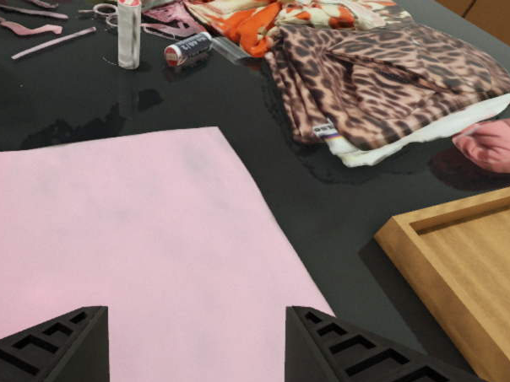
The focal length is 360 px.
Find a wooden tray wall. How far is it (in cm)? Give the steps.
Pixel: (467, 325)
Opposite edges: (448, 320), (472, 300)
Size in pixels = sqrt((472 - 448)^2 + (320 - 300)^2) = 31 px
Physical size: about 1.9 cm
Distance = focal length * physical size / size in pixels = 360 * 1.9 / 31 = 22.1 cm
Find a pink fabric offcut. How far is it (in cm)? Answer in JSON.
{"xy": [59, 16], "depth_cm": 38.8}
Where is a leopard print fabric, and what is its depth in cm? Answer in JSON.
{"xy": [429, 79], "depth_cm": 34.0}
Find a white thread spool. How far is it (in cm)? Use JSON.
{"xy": [127, 51], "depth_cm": 33.6}
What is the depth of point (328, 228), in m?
0.265
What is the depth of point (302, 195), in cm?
28.2
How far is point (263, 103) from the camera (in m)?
0.355
